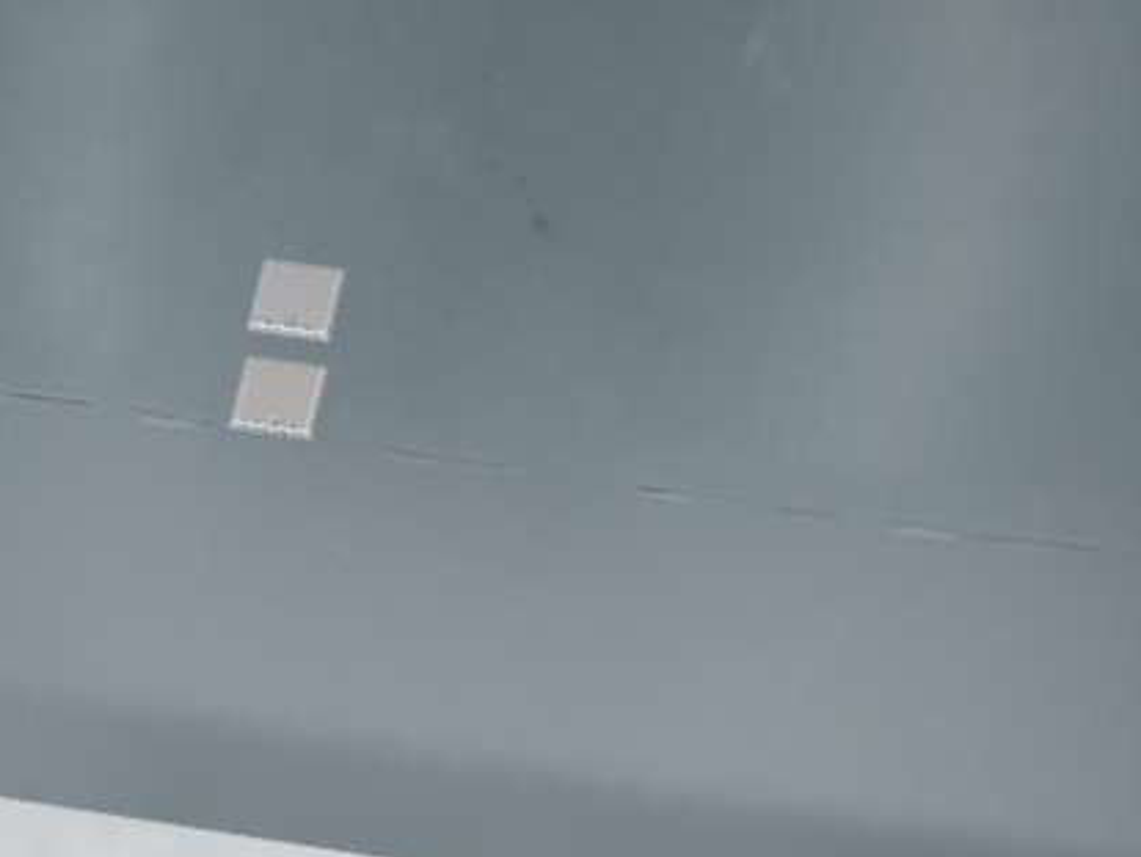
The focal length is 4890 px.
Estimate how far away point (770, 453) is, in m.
5.554
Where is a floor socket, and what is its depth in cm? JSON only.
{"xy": [276, 298], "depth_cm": 568.9}
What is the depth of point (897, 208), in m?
5.685
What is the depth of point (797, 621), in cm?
545.6
